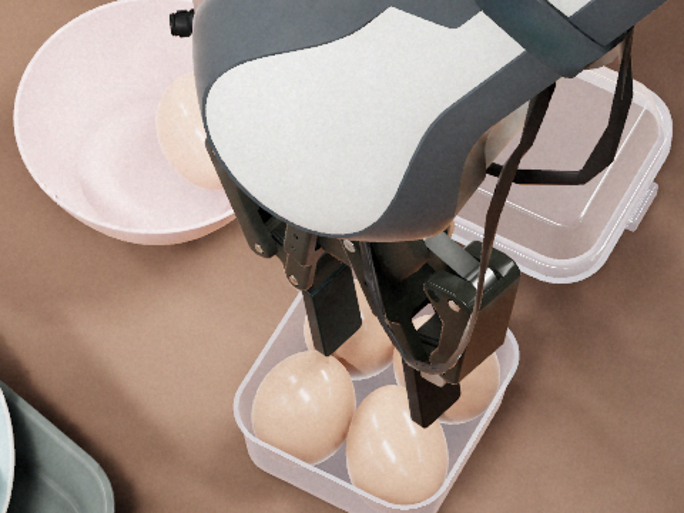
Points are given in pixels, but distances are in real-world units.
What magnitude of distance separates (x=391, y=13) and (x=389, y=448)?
41.6 cm

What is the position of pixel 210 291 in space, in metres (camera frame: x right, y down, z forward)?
(-0.055, 0.015, 1.458)

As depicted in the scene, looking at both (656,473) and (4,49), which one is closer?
(656,473)

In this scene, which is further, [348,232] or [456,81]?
[348,232]

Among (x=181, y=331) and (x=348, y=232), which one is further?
(x=181, y=331)

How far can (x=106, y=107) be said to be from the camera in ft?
4.908

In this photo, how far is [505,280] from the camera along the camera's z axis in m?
1.247

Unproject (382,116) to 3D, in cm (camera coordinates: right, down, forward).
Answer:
(1.2, -4.1, 100.5)

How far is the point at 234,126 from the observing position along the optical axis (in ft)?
3.402

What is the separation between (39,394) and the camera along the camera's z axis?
1.432 metres

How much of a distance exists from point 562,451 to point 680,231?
0.388 feet

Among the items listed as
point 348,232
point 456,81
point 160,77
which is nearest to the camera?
point 456,81

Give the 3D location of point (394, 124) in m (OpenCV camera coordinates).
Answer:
(0.015, -0.038, 1.006)

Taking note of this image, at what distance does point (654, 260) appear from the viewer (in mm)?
1468

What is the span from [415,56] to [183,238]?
0.461 metres

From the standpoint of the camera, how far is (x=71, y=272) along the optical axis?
1462mm

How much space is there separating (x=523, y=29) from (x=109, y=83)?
561 millimetres

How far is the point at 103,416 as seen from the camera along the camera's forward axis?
1427mm

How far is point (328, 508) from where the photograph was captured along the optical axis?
4.615ft

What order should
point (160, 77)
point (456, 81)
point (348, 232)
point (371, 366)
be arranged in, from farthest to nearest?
point (160, 77), point (371, 366), point (348, 232), point (456, 81)

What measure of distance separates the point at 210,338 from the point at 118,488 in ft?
0.257

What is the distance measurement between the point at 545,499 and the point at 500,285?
0.188 metres

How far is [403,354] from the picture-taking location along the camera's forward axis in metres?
1.230
